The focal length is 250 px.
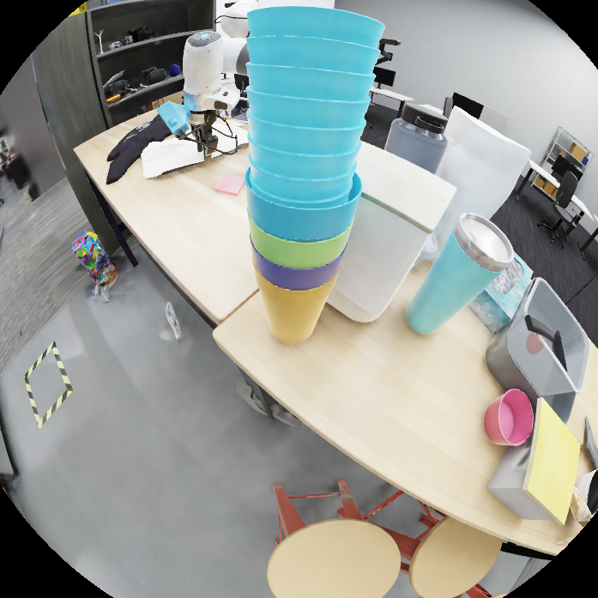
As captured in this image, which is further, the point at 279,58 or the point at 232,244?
the point at 232,244

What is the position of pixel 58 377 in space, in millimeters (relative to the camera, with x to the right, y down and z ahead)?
(-1670, 559, 1116)

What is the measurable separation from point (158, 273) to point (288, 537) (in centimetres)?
176.4

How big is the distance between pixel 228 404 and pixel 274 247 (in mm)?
1234

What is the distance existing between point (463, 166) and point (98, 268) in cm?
206.1

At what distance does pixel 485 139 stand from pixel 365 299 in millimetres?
303

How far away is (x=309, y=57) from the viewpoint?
0.076 metres

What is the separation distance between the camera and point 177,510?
0.844 m

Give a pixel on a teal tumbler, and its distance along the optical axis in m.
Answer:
[467,257], 0.225 m

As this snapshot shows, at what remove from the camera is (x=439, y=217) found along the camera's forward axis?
185 mm

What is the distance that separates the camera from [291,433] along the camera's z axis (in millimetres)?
1142

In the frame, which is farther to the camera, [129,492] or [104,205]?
[104,205]

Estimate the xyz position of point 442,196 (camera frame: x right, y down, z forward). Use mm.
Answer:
(140, -99, 203)

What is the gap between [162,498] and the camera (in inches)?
34.25

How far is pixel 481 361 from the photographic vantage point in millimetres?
342

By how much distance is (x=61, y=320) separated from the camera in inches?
52.99

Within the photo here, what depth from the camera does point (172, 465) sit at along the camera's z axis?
38.69 inches

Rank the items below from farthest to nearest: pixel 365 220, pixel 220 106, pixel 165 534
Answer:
pixel 165 534 > pixel 220 106 > pixel 365 220

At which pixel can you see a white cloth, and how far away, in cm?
[172, 158], 60.0 cm

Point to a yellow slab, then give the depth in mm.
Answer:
(544,436), 182 mm
